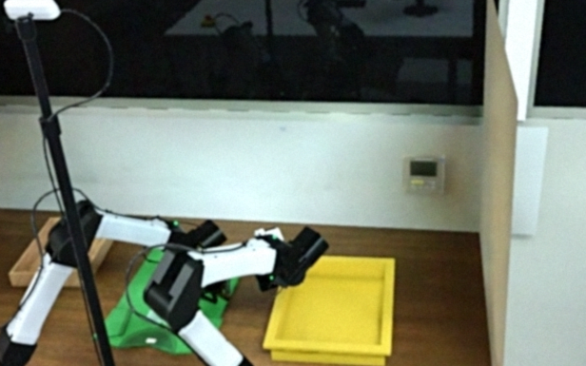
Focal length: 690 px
(1) Camera distance of the tub at [302, 324]? (in feet) Use a full sentence.
Solution: The tub at [302, 324] lies at roughly 5.8 feet from the camera.
(2) How much is the distance from point [466, 261] to the tub at [302, 324]? (in feet) Use a full sentence.
Solution: As the crow flies, point [466, 261] to the tub at [302, 324] is 1.7 feet.
(3) Is point [466, 261] nearer the camera than point [198, 300], or is it the reverse? Use a full sentence.
Solution: Looking at point [466, 261] and point [198, 300], the camera sits closer to point [198, 300].
(4) Please report the distance between the lens and point [362, 54]. (in feet) Use a full sentence.
Solution: Along the camera's viewing axis, point [362, 54] is 6.3 feet out.
(5) Checking: how far is point [563, 95] from my camera right now? (in feet) Use a full sentence.
Solution: Looking through the camera, point [563, 95] is about 6.1 feet away.
(6) dist point [362, 54] to point [563, 95]? (in feet) Use a full sentence.
Solution: A string stretched from point [362, 54] to point [563, 95] would measure 1.8 feet.
